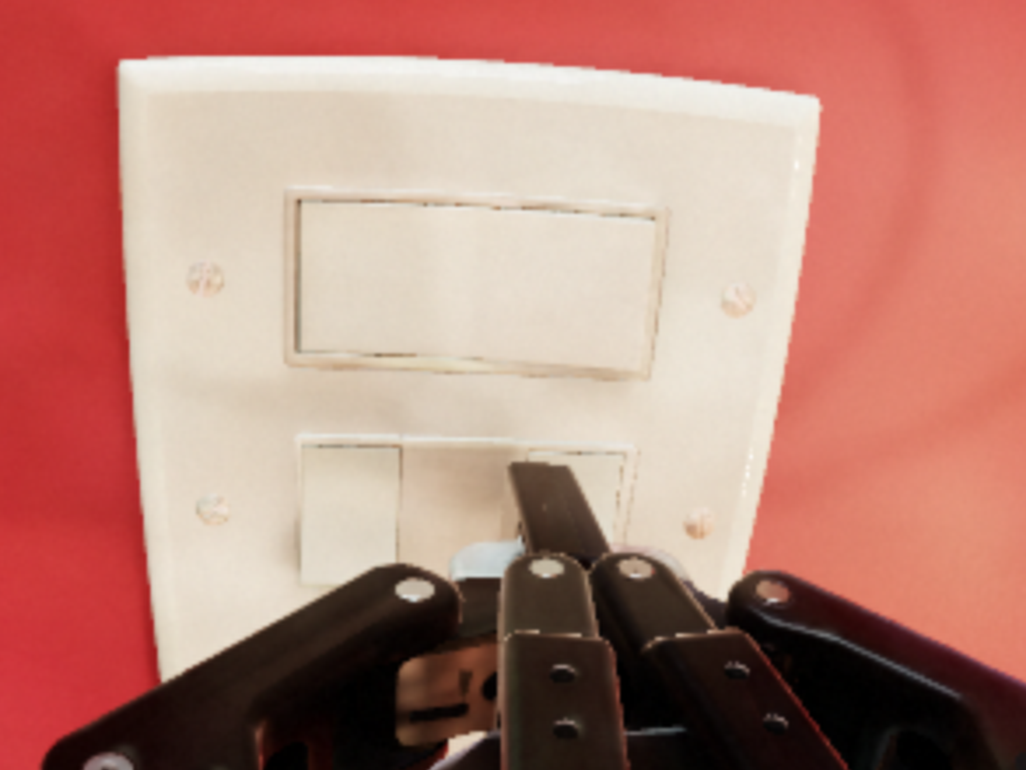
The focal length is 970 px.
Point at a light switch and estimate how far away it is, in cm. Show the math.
Pixel: (530, 306)
Edge pixels: (298, 273), (647, 294)
Size in pixels = √((647 − 298)² + (294 − 273)²) = 350 px
True size ≈ 6.0 cm
Distance = focal length × true size ÷ size in pixels = 970 × 6.0 ÷ 350 = 16.6 cm
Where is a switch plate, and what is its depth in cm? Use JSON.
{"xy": [386, 134], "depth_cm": 15.3}
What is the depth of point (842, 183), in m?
0.16
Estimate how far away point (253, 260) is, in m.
0.16
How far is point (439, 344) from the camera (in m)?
0.17
